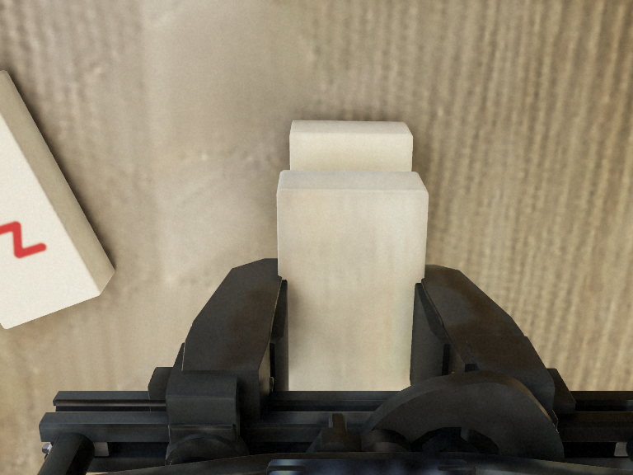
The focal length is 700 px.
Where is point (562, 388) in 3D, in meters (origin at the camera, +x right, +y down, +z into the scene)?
(0.041, 0.025, 0.115)

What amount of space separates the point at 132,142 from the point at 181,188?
0.69 inches

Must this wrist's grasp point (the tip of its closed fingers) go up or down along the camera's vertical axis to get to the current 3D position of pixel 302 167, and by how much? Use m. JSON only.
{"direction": "up", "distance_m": 0.032}

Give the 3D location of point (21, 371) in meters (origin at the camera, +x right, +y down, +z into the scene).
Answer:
(-0.088, 0.040, 0.208)

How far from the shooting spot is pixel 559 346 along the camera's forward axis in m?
0.20

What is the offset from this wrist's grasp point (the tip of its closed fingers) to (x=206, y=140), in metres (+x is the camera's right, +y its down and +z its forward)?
(-0.036, -0.041, 0.028)

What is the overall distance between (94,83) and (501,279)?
4.78 inches

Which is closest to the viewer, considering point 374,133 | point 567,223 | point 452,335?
point 452,335

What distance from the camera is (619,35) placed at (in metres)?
0.17

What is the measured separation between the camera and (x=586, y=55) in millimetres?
174

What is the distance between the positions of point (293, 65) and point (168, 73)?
0.03 meters

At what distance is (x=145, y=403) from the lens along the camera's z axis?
0.12 metres

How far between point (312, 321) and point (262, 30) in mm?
75

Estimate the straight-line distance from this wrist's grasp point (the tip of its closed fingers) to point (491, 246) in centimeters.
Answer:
5.8

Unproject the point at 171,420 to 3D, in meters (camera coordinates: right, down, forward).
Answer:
(-0.022, 0.027, 0.104)

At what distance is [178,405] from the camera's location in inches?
4.07

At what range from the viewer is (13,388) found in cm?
21.0

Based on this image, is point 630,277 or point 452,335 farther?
point 630,277

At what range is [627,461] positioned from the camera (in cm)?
11.1

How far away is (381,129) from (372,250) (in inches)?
1.69

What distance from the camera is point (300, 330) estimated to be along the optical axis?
14.6 centimetres

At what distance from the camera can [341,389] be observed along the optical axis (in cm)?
15.1

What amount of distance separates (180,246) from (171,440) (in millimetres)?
93

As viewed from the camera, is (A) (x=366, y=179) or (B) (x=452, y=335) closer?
(B) (x=452, y=335)

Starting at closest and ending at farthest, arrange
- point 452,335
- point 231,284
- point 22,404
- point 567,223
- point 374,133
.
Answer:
point 452,335, point 231,284, point 374,133, point 567,223, point 22,404

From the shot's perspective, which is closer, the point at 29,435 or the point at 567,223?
the point at 567,223

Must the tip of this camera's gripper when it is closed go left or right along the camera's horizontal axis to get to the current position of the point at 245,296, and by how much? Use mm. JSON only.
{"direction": "left", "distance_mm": 21}
